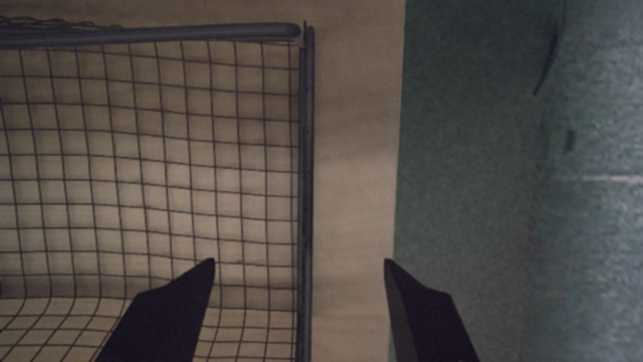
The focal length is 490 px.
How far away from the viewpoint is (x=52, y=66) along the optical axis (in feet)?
0.786

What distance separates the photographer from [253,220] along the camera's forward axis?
0.256 metres

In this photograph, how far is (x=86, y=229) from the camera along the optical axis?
256mm

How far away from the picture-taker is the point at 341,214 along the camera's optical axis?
0.255 metres

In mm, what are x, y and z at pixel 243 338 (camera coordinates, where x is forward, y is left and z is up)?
(269, 43, -86)

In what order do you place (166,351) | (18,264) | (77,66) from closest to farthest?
1. (166,351)
2. (77,66)
3. (18,264)

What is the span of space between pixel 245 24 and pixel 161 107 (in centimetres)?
13.5

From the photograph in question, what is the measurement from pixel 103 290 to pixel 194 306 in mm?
157

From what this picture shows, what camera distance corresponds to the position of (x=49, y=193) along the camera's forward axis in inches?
9.92

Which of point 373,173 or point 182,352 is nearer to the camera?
point 182,352

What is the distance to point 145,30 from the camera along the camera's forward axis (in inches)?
4.75

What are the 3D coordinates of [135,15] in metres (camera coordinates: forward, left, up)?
(0.235, 0.089, 0.079)

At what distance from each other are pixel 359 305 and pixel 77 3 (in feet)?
0.674

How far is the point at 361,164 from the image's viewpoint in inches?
9.84

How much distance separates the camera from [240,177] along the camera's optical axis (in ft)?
0.811

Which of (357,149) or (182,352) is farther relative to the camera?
(357,149)

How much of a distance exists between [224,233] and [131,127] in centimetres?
7.1
